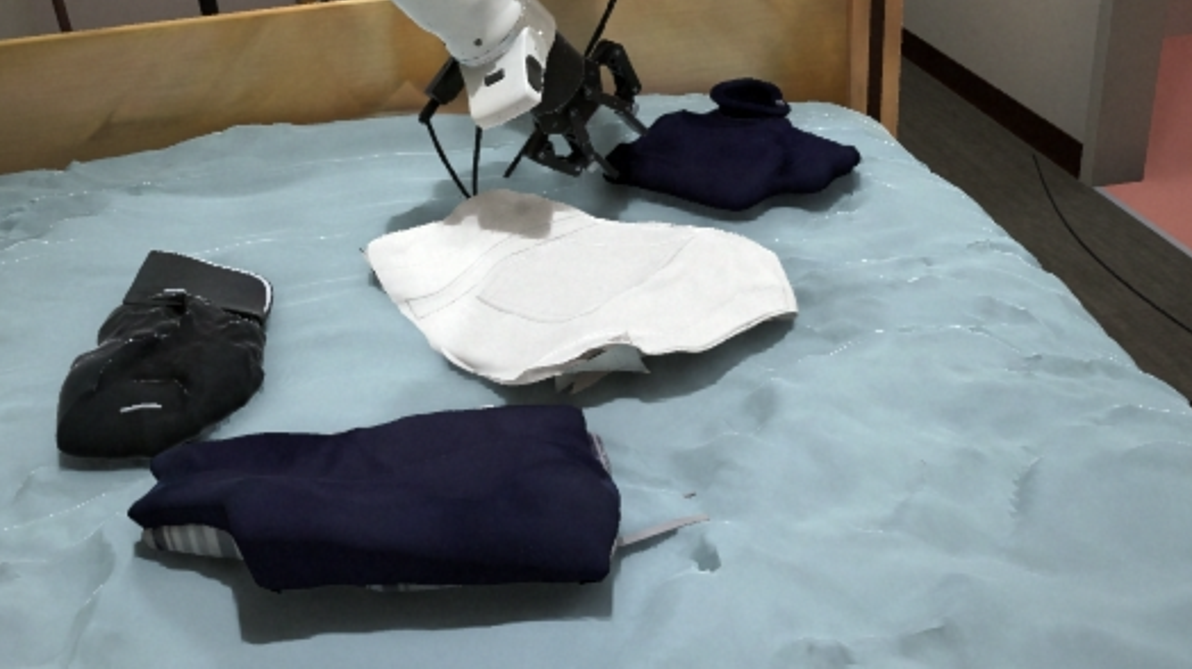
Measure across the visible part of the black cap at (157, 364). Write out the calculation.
Actual size ≈ 13.2 cm
Edge pixels: (97, 348), (258, 391)
Size in pixels = √((258 - 97)² + (391 - 348)²) = 167 px
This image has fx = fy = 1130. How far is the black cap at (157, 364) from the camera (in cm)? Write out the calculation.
Depth = focal length · actual size / size in pixels = 1130 · 13.2 / 167 = 89.3 cm
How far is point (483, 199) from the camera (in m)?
1.07
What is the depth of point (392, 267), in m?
1.01
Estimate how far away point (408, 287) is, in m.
0.99
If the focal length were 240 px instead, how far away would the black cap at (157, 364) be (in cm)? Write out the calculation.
Depth = focal length · actual size / size in pixels = 240 · 13.2 / 167 = 19.0 cm
